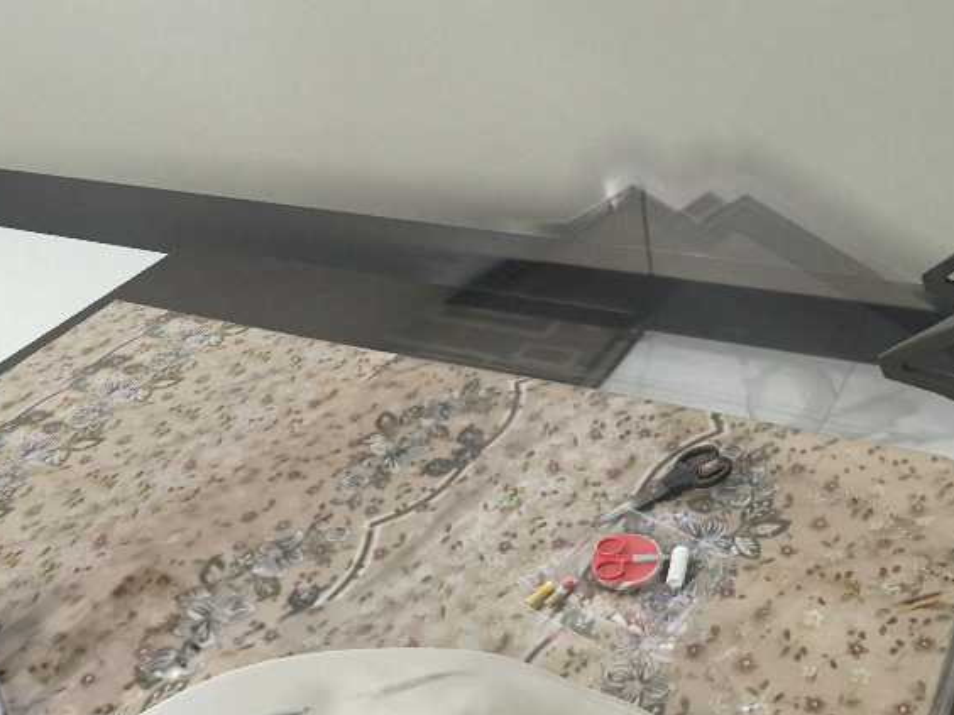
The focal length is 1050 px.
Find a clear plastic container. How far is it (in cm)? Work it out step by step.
Pixel: (618, 622)
Opposite edges: (565, 647), (673, 527)
Apparent size = √((673 - 565)² + (647 - 527)²) = 161 px
Actual size ≈ 10.9 cm
Depth = focal length · actual size / apparent size = 1050 · 10.9 / 161 = 71.1 cm
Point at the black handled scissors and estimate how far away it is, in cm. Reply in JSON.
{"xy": [670, 480], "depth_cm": 74.8}
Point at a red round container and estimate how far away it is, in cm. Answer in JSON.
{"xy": [635, 570], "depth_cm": 68.1}
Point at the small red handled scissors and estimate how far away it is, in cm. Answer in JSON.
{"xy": [616, 558], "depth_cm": 68.6}
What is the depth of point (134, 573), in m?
0.748
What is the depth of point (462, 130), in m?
2.124
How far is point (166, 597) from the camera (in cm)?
72.5
